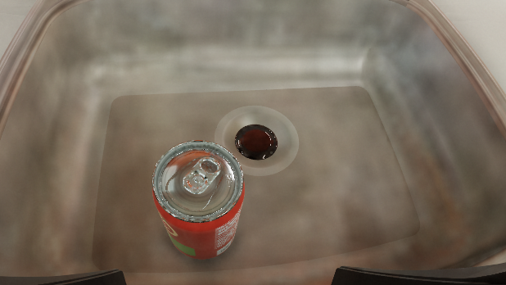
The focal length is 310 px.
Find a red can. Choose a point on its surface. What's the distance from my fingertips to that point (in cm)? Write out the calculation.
Where the fingertips would meet: at (230, 284), depth ~ 9.2 cm
Red can: at (199, 196), depth ~ 17.2 cm
Forward = object depth - fingertip depth = 17.2 - 9.2 = 8.0 cm
Right of the fingertips ~ -1.5 cm
Down from the fingertips ~ -0.7 cm
Straight-line distance = sqrt(forward**2 + right**2 + down**2) = sqrt(8.0**2 + (-1.5)**2 + (-0.7)**2) = 8.2 cm
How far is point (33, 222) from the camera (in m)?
0.215
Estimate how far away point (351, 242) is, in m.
0.247
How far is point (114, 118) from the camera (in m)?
0.333
